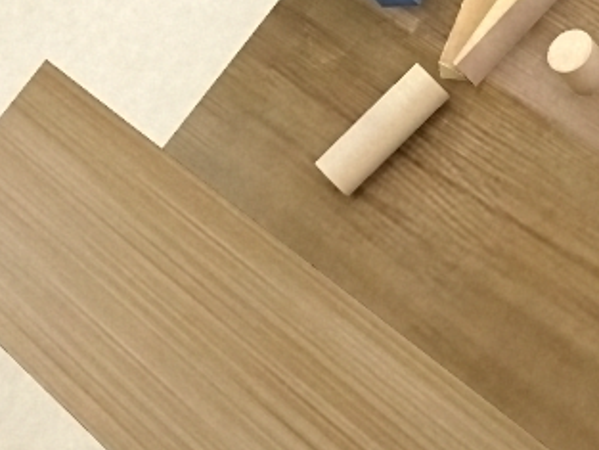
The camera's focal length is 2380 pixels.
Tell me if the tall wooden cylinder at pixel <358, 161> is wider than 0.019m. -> yep
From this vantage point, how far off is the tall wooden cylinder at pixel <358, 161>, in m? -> 1.46m
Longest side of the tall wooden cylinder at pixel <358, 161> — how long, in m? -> 0.09m
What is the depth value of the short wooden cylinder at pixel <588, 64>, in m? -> 1.40m
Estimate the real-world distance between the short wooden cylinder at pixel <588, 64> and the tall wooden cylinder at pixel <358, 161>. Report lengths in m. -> 0.16m
